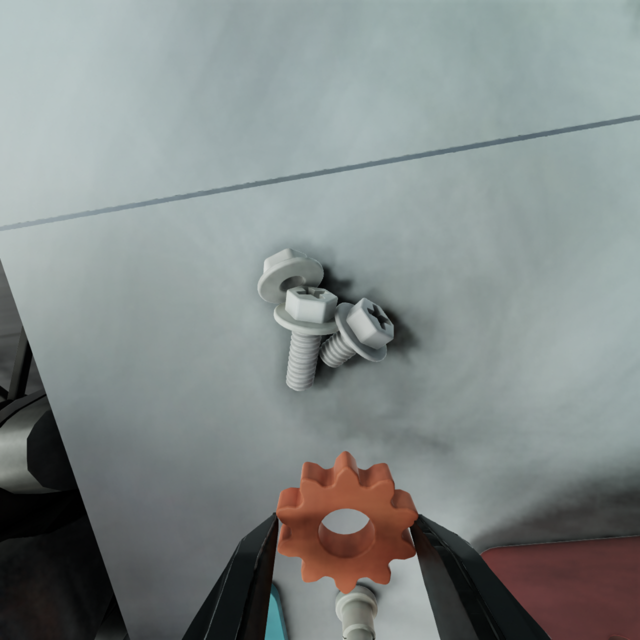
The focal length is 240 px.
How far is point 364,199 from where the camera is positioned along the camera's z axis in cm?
12.3

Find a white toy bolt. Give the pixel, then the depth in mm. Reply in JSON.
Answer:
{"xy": [370, 338], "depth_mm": 105}

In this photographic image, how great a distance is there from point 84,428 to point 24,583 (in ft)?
0.472

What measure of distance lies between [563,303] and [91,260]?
0.259m

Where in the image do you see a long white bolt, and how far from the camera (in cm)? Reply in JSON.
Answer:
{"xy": [309, 322], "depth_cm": 10.4}

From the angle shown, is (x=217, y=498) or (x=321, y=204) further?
(x=217, y=498)

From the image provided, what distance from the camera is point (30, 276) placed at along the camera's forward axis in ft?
0.434

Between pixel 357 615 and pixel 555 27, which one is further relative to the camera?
pixel 357 615

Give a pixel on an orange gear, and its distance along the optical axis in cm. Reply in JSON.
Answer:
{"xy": [316, 553], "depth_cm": 9.0}

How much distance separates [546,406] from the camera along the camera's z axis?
0.451ft

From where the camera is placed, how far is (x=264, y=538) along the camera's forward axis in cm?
7.5

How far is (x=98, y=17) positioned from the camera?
11.3 centimetres

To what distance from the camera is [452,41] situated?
4.39 inches

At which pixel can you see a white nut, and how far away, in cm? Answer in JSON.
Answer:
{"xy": [293, 263], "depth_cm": 10.0}

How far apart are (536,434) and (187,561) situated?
9.34 inches

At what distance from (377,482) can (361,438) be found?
59mm

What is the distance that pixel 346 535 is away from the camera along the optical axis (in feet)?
0.322

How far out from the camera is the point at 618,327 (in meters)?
0.130

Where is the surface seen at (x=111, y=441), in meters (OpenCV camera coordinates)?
(-0.129, 0.075, 0.147)

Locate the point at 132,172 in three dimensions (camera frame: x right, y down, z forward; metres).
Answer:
(-0.097, -0.077, 0.123)
